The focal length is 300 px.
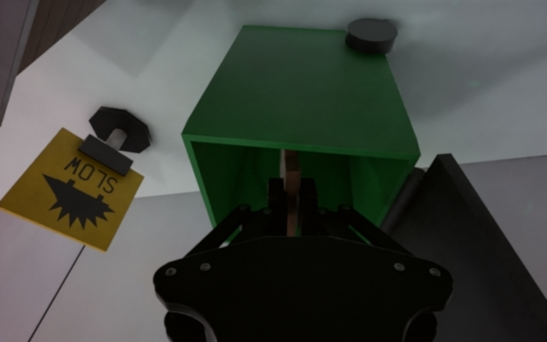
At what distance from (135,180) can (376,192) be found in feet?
0.742

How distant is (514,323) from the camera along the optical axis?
8.5 cm

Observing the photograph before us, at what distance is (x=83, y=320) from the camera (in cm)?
30.0

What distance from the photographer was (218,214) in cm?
18.9

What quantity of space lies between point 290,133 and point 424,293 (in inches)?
2.96

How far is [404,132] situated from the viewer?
0.416ft

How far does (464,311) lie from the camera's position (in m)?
0.106

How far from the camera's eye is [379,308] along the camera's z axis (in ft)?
0.259

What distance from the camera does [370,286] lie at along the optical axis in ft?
0.280

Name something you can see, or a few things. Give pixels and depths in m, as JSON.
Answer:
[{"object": "sign stand", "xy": [127, 134], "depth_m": 0.293}]

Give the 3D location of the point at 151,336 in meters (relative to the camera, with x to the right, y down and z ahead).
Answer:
(-0.109, 0.148, 0.265)

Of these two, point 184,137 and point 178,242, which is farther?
point 178,242

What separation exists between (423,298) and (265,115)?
0.092m

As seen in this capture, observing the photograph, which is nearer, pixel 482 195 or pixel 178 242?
pixel 482 195

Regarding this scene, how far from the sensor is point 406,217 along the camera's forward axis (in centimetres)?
14.2

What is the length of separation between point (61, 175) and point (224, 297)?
0.225 metres

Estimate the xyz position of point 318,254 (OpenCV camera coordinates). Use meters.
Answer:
(0.015, 0.027, 0.097)
